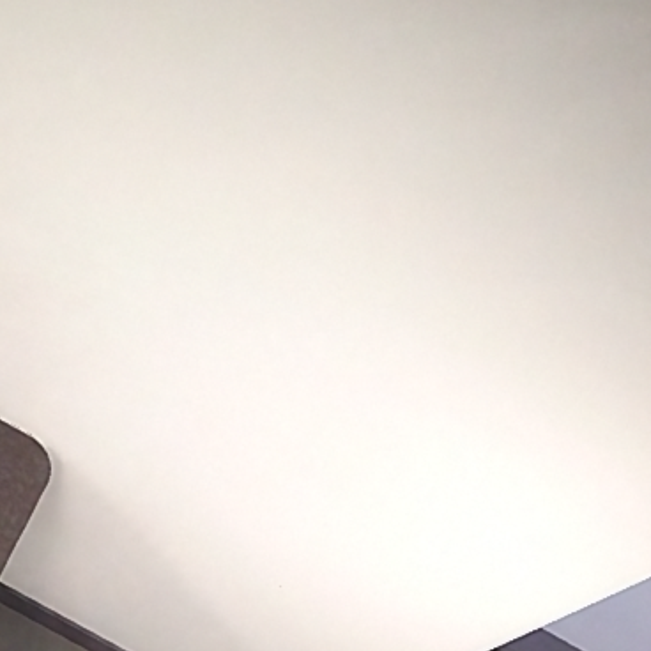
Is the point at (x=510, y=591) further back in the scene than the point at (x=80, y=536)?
No
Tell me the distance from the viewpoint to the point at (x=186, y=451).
About 276 cm.
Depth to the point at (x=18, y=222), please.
Approximately 241 cm.
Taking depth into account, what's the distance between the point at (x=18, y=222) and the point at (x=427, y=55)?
Looks like 72 cm.
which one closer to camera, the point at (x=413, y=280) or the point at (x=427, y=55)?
Pretty sure it's the point at (x=427, y=55).
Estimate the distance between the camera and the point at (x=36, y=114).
That's 219 cm.
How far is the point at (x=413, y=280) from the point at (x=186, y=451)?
Close to 68 cm.
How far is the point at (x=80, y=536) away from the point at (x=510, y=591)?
Looks like 76 cm.
